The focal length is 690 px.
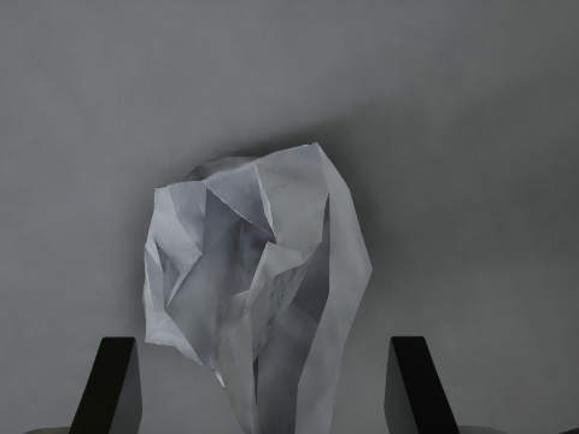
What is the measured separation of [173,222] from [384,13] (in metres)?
0.082

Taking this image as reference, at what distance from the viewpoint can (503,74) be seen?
202 mm

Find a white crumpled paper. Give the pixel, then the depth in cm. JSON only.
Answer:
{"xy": [223, 291], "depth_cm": 18.8}

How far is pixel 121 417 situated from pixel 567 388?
0.584 ft

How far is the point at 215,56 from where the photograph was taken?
0.199 m

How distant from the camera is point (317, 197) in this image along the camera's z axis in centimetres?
16.4

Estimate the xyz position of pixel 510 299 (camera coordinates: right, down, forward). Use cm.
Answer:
(7.4, 2.7, 23.4)

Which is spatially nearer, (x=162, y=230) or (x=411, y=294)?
(x=162, y=230)

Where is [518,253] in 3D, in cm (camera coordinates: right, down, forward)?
(7.4, 1.2, 22.7)

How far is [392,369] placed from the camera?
14.8cm

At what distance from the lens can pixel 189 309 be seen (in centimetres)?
17.7

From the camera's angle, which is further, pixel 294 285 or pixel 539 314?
pixel 539 314

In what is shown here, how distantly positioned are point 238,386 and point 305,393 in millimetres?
42

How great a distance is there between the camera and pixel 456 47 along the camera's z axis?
0.199 meters

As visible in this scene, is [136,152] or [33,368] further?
[33,368]

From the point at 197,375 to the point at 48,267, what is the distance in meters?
0.065

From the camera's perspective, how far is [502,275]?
231 millimetres

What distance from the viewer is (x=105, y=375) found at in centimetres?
13.4
